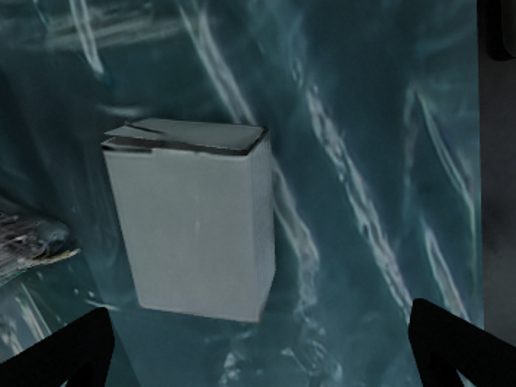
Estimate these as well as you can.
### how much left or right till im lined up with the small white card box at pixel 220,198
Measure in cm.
That's 2.1cm left.

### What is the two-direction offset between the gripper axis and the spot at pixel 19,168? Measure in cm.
Move 18.5cm left and 2.2cm down.

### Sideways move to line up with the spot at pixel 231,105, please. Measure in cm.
Close to 1.6cm left.

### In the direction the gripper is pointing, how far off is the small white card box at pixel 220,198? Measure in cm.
Roughly 9.9cm.

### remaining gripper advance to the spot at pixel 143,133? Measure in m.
0.119m ahead.

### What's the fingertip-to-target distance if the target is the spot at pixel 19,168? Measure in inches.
10.6in in a straight line.

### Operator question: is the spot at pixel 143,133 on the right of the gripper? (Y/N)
N

